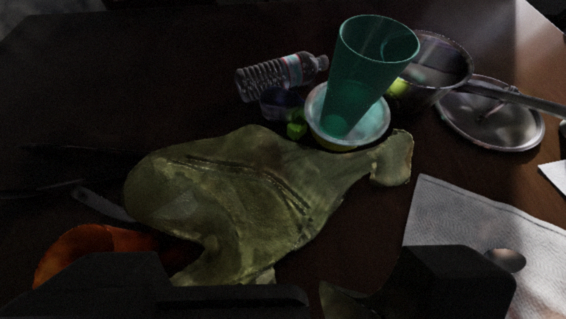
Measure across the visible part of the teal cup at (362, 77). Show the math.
True size ≈ 7.9 cm
Opposite edges: (333, 53), (383, 94)
Apparent size = √((383 - 333)² + (94 - 53)²) = 65 px
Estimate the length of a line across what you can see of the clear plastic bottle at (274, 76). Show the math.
True size ≈ 18.0 cm
Opposite edges: (237, 87), (321, 63)
Apparent size = √((321 - 237)² + (87 - 63)²) = 87 px
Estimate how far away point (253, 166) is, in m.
0.26
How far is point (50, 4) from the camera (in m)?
0.59
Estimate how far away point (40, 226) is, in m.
0.28
